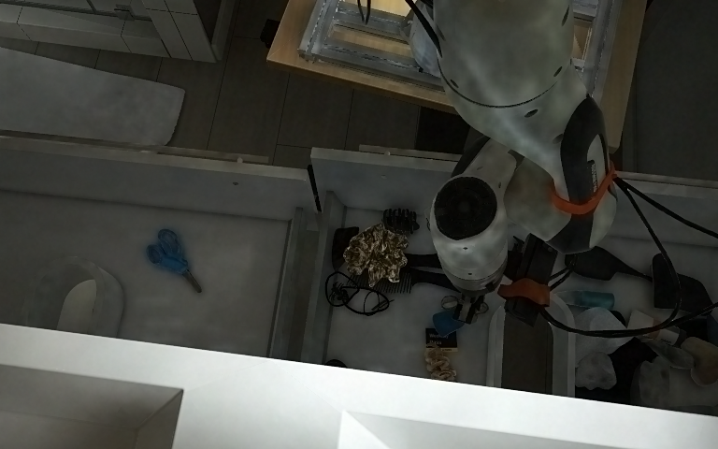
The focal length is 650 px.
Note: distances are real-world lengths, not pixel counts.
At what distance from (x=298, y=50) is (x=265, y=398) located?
1.903 feet

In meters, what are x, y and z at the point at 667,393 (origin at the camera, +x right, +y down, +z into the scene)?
(0.451, 0.247, 0.950)

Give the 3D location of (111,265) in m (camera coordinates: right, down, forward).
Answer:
(-0.428, 0.070, 1.124)

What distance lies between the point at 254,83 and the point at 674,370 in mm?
1377

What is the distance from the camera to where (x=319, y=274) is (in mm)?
1029

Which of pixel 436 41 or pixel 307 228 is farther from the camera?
pixel 307 228

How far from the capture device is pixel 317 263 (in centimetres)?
103.6

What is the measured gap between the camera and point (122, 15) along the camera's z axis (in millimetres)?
1890

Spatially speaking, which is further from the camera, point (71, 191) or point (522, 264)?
point (71, 191)

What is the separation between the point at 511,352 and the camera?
1.660 meters

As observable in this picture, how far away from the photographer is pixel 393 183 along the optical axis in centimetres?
102.0

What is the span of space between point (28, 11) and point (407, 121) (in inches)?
46.14

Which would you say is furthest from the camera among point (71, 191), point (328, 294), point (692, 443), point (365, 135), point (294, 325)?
point (365, 135)

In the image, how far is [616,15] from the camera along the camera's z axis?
3.547ft

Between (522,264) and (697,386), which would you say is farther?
(697,386)

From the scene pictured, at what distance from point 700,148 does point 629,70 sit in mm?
396

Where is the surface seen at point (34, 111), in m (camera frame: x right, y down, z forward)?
(-0.956, -0.331, 1.910)

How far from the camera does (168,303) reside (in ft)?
3.606

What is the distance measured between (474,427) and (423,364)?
0.914 ft

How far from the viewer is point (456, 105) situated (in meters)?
0.570

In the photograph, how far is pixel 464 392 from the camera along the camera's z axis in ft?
2.560

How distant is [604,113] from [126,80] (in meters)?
1.420

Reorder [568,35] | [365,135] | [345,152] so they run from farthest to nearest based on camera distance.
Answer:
1. [365,135]
2. [345,152]
3. [568,35]
